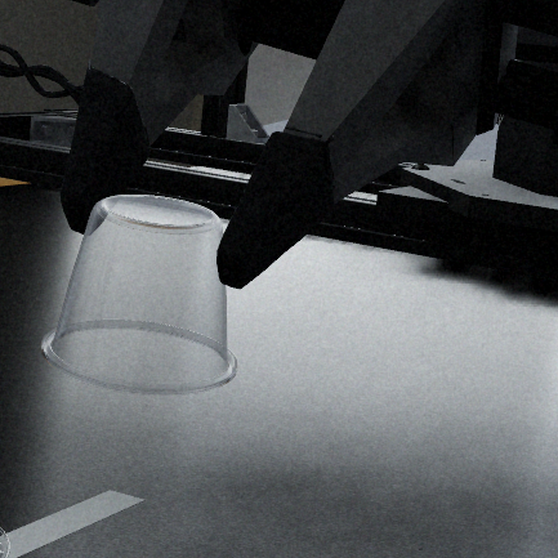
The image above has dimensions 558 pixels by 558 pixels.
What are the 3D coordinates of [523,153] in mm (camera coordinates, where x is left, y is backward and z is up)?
(-108, -621, 55)

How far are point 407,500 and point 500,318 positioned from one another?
0.216 meters

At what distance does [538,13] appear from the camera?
319 millimetres

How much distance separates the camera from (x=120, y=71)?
31.2cm

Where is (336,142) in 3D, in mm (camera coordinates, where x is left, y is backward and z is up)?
(-12, -300, 29)

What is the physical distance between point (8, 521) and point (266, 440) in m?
0.087

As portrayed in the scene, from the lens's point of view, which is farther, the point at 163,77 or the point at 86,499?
the point at 163,77

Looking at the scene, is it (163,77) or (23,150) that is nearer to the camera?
(163,77)

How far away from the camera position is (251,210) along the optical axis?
0.294m

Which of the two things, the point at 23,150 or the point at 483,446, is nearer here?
the point at 483,446

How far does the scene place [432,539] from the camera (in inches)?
12.03

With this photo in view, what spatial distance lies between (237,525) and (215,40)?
0.126m

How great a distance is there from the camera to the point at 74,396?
38.6 centimetres

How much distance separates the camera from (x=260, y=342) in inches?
18.32

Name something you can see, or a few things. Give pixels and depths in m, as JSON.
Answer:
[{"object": "clear plastic cup", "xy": [135, 327], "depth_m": 0.293}]

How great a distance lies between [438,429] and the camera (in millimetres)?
386

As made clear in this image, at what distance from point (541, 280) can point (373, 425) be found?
10.15 inches

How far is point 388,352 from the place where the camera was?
1.531ft
